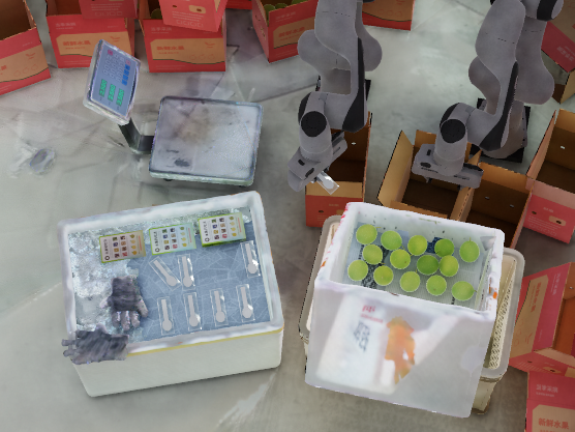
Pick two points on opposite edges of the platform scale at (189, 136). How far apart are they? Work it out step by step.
True span ≈ 59.3 cm
Edge pixels: (84, 90), (256, 160)
Span in the image = √((256 - 84)² + (160 - 90)²) = 186 px
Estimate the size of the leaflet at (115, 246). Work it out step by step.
True span ≈ 12.8 cm
Edge pixels: (100, 249), (144, 243)
Span in the image = √((144 - 100)² + (249 - 243)²) = 44 px
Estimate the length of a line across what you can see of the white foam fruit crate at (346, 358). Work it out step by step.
True span ≈ 43.7 cm
Edge pixels: (314, 288), (493, 326)
Span in the image = √((493 - 314)² + (326 - 288)²) = 183 px
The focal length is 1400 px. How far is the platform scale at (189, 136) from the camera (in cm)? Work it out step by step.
Distance = focal length × true span / span in the image = 1400 × 59.3 / 186 = 446.3 cm
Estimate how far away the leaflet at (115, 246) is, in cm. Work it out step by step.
Distance = focal length × true span / span in the image = 1400 × 12.8 / 44 = 407.3 cm
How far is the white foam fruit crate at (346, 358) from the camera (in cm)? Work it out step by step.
Distance = focal length × true span / span in the image = 1400 × 43.7 / 183 = 334.3 cm
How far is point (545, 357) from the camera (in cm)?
387.5
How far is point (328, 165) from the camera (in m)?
3.961
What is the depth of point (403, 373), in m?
3.456
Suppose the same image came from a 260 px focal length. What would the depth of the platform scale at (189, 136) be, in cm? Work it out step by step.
Distance = focal length × true span / span in the image = 260 × 59.3 / 186 = 82.9 cm
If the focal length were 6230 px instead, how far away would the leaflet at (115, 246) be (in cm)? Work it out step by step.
Distance = focal length × true span / span in the image = 6230 × 12.8 / 44 = 1812.4 cm
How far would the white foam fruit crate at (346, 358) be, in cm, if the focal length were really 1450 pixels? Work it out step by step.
Distance = focal length × true span / span in the image = 1450 × 43.7 / 183 = 346.3 cm
